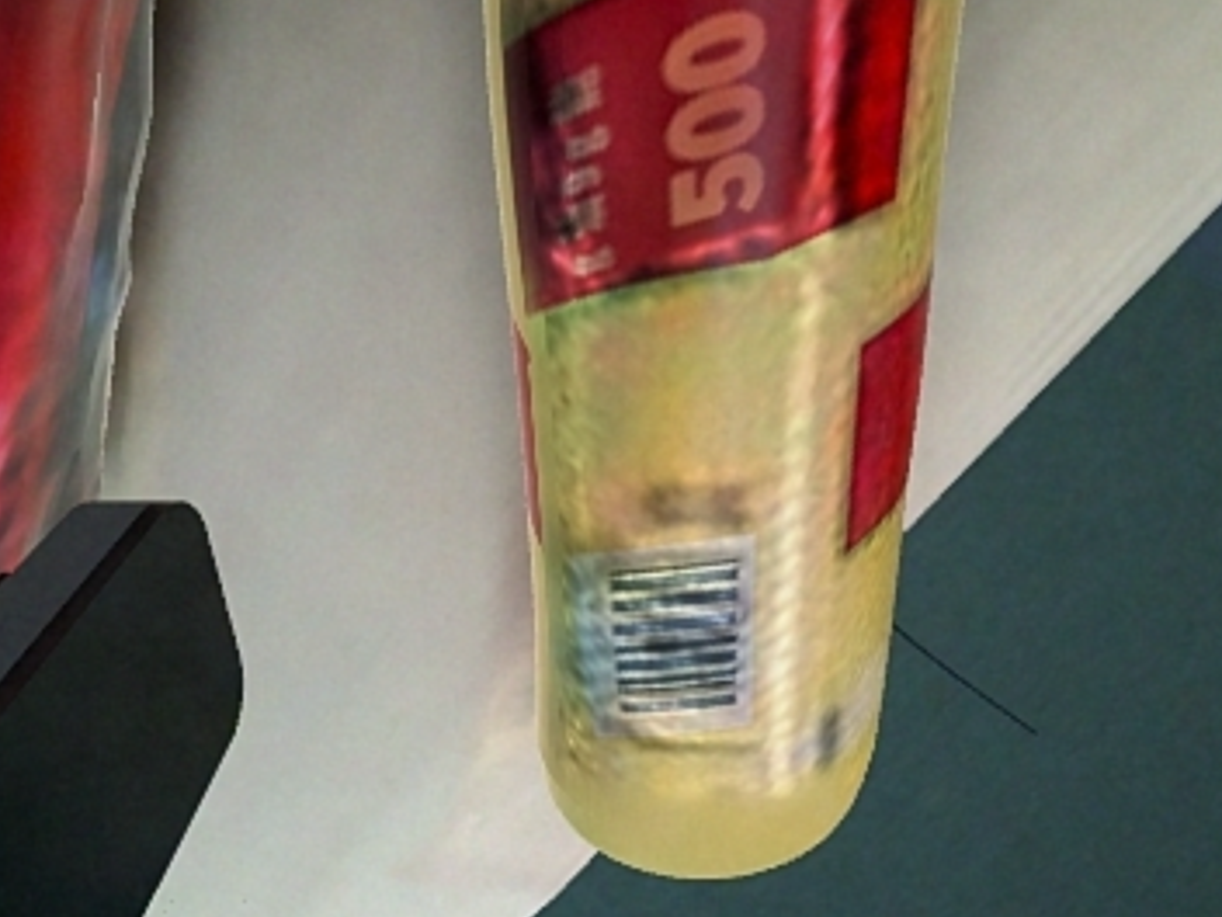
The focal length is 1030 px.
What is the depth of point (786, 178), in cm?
11.1
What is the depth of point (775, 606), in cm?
14.0
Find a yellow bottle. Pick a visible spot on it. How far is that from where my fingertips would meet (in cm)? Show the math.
Where the fingertips would meet: at (760, 556), depth ≈ 8.6 cm
Yellow bottle: at (758, 50), depth ≈ 10.4 cm
Forward = object depth - fingertip depth = 10.4 - 8.6 = 1.8 cm
Right of the fingertips ≈ 0.1 cm
Down from the fingertips ≈ -5.0 cm
Total distance = √(forward² + right² + down²) = √(1.8² + 0.1² + (-5.0)²) = 5.3 cm
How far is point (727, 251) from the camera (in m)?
0.114
